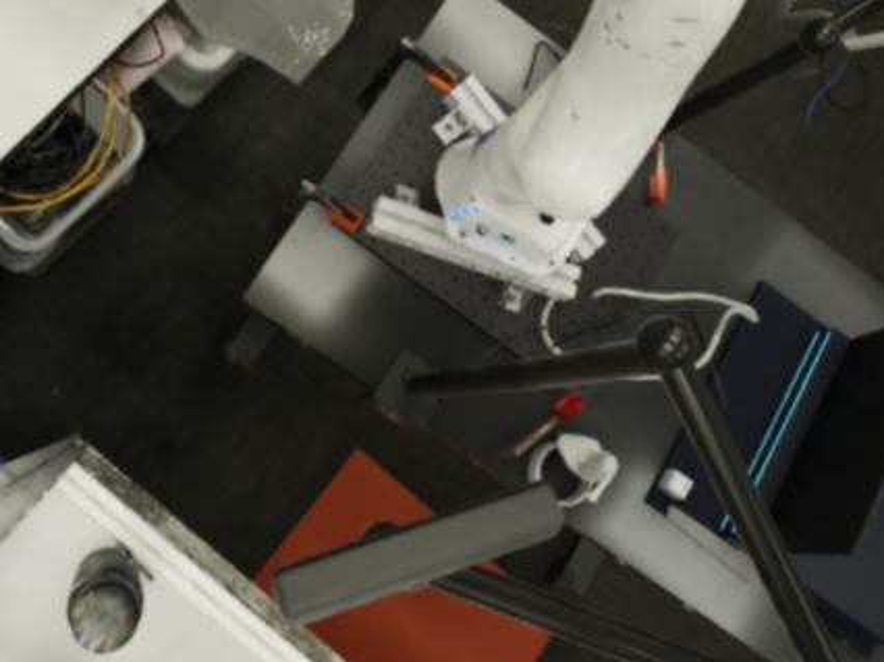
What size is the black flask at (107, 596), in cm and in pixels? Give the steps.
Physical span ≈ 12.3 cm
Edge pixels: (90, 651), (124, 544)
Span in pixels = √((124 - 90)² + (651 - 544)²) = 112 px
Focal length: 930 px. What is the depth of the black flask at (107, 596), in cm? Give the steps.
Distance = focal length · physical span / span in pixels = 930 · 12.3 / 112 = 102.1 cm
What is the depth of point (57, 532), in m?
1.20
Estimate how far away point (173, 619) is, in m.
1.21
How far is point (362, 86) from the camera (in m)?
2.20
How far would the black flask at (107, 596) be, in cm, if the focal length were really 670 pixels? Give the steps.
Distance = focal length · physical span / span in pixels = 670 · 12.3 / 112 = 73.6 cm
